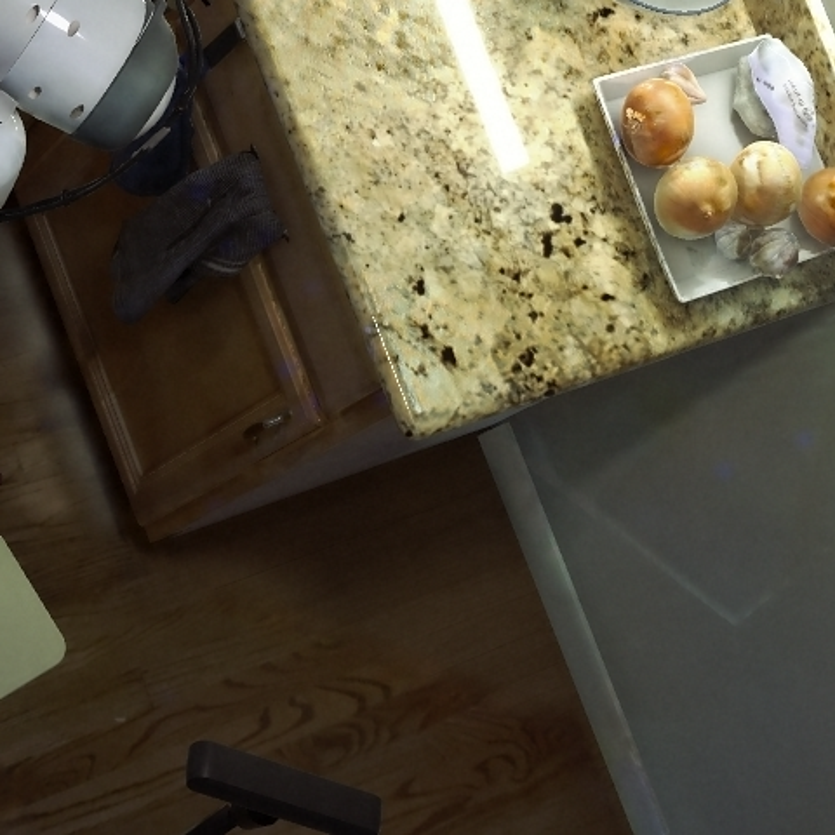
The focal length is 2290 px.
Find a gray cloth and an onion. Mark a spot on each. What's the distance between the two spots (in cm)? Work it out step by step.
Gray cloth: pixel (181, 220), depth ≈ 256.3 cm
Onion: pixel (761, 195), depth ≈ 253.9 cm
Gap across the image ≈ 64.6 cm
Depth gap = 256.3 - 253.9 = 2.4 cm
Straight-line distance = √(gap across the image² + depth gap²) = √(64.6² + 2.4²) = 64.6 cm
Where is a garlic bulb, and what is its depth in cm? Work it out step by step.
Location: (785, 247)
Edge pixels: (760, 273), (789, 232)
Apparent size = √((789 - 760)² + (273 - 232)²) = 50 px
Real size ≈ 5.7 cm
Distance from the camera = focal length · real size / apparent size = 2290 · 5.7 / 50 = 261.1 cm
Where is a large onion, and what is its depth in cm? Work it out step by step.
Location: (679, 199)
Edge pixels: (654, 198), (737, 198)
Apparent size = 737 - 654 = 83 px
Real size ≈ 9.2 cm
Distance from the camera = focal length · real size / apparent size = 2290 · 9.2 / 83 = 253.8 cm
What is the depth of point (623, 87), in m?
2.59
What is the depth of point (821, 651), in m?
3.00
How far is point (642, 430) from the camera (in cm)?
318.1
